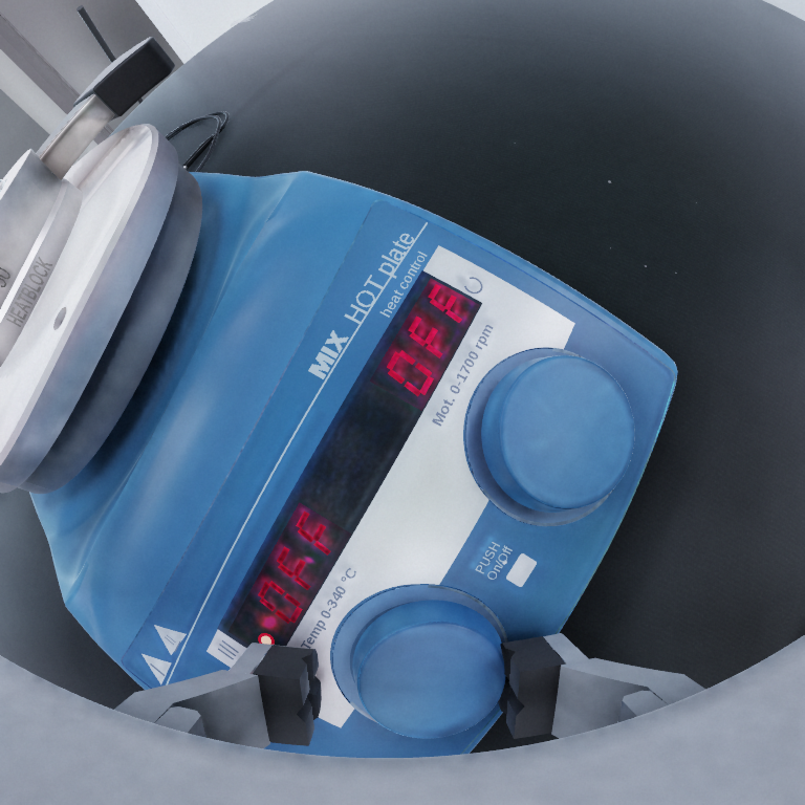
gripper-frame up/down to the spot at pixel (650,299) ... up by 107 millimetres
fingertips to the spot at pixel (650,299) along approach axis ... 34 millimetres
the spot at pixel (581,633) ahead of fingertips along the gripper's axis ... 26 millimetres
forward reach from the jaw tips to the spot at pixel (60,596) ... 96 millimetres
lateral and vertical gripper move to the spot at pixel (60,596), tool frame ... left by 213 millimetres and down by 46 millimetres
